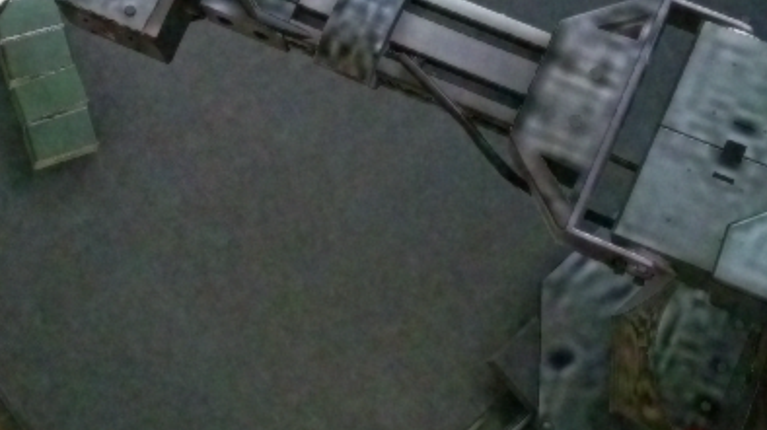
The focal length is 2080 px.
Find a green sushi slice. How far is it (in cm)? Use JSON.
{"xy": [30, 61], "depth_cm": 114.0}
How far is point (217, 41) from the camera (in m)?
1.191
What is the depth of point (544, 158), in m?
0.774
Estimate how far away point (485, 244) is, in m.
1.184
